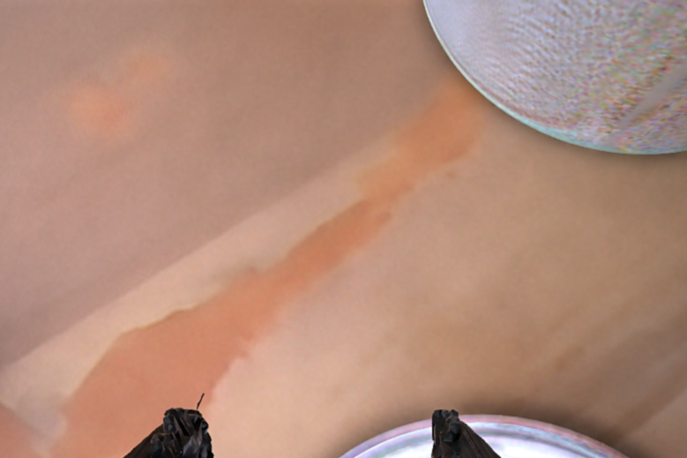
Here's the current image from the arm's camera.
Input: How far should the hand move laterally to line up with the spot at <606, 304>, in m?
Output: right: 0.108
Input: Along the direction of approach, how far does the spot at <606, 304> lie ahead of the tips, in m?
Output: 0.145
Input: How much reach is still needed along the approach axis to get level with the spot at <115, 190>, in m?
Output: 0.171
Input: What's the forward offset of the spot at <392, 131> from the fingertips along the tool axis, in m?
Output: 0.193
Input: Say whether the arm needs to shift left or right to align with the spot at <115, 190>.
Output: left
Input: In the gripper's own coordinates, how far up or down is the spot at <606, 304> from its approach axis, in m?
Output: down: 0.065
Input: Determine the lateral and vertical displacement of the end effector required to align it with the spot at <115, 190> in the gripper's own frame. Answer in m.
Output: left: 0.086, then down: 0.034
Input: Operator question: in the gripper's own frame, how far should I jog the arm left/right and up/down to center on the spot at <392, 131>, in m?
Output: right: 0.026, then down: 0.014
